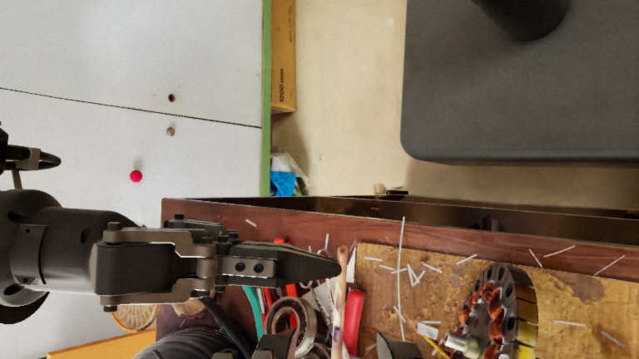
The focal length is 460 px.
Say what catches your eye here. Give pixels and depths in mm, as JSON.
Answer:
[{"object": "ball bearing", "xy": [297, 307], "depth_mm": 502}, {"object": "round stator", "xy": [490, 298], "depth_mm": 331}, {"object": "small wooden stick", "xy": [341, 253], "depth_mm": 251}]

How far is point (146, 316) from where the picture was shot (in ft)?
1.860

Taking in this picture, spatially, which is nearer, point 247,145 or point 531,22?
point 531,22

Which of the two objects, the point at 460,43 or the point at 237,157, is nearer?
the point at 460,43

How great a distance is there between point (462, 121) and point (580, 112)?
0.726 ft

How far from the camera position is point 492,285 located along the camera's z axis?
349mm

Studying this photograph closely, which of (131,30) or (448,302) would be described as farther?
(131,30)

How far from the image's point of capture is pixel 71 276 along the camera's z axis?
9.73 inches

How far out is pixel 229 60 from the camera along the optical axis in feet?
4.352

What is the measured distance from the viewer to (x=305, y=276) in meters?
0.249

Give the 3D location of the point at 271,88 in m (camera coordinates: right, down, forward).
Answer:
(-0.156, -0.297, 1.492)

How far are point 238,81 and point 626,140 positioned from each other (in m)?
0.978

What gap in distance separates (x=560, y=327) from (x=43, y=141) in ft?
3.197

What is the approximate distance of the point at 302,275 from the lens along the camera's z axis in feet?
0.816

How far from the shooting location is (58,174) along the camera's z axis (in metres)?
0.963

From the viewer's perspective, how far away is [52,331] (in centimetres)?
94.3

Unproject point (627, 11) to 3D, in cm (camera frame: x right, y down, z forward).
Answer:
(53.7, -29.4, 79.8)

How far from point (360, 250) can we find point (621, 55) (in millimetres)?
649
